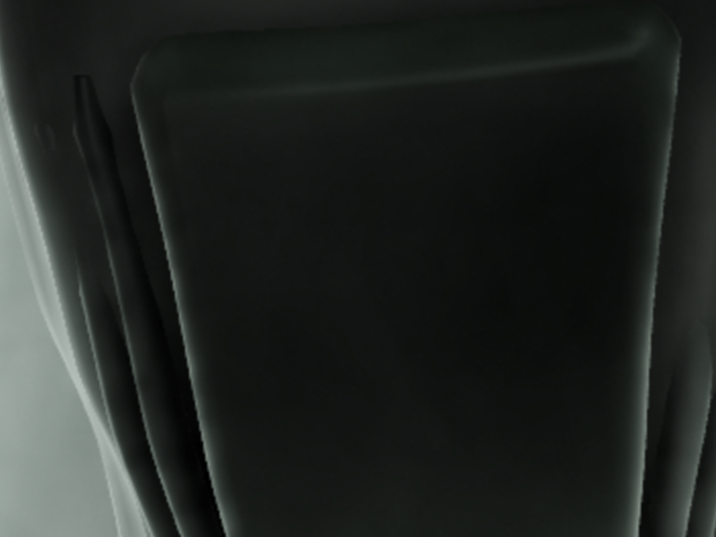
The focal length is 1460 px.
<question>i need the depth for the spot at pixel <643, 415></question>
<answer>Around 6.9 cm.</answer>
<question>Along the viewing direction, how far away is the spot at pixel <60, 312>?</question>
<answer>Maybe 7.3 cm.</answer>
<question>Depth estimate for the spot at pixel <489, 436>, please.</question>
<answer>Around 6.7 cm.</answer>
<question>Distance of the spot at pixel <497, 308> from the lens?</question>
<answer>6.3 cm from the camera.</answer>
